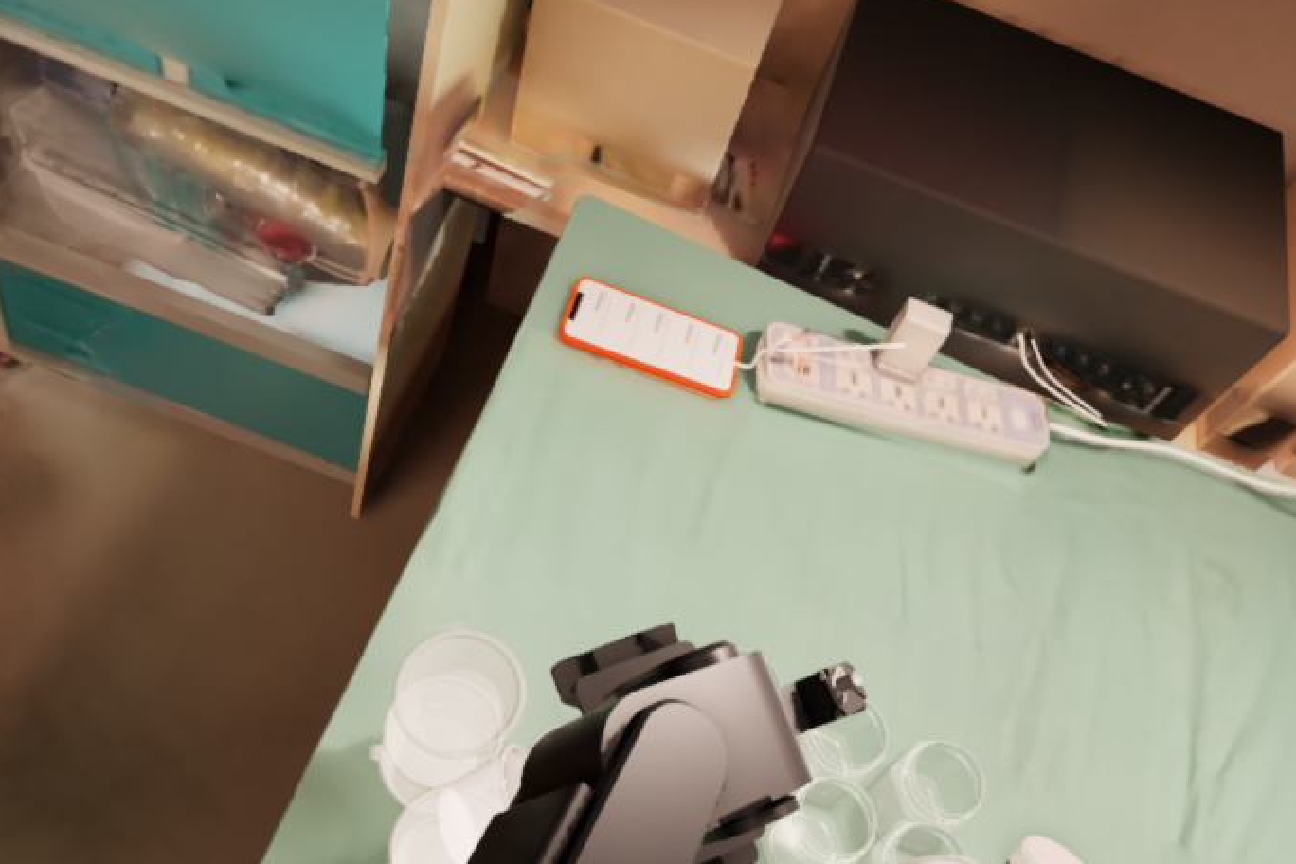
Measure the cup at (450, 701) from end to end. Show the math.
Physical size ≈ 7.4 cm
Edges: (412, 740), (506, 646)
Size in the image = √((506 − 412)² + (740 − 646)²) = 133 px
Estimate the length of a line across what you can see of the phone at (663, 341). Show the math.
Physical size ≈ 15.3 cm
Edges: (566, 307), (738, 367)
Size in the image = √((738 − 566)² + (367 − 307)²) = 182 px
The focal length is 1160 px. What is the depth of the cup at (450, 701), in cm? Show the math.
Distance = focal length × physical size ÷ size in the image = 1160 × 7.4 ÷ 133 = 64.5 cm
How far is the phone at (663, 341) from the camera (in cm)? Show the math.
Distance = focal length × physical size ÷ size in the image = 1160 × 15.3 ÷ 182 = 97.5 cm
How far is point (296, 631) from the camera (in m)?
1.374
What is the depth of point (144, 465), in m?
1.438
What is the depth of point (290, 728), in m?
1.316
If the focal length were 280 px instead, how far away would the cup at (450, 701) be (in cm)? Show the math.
Distance = focal length × physical size ÷ size in the image = 280 × 7.4 ÷ 133 = 15.6 cm
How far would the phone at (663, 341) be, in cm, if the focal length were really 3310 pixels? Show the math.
Distance = focal length × physical size ÷ size in the image = 3310 × 15.3 ÷ 182 = 278.3 cm
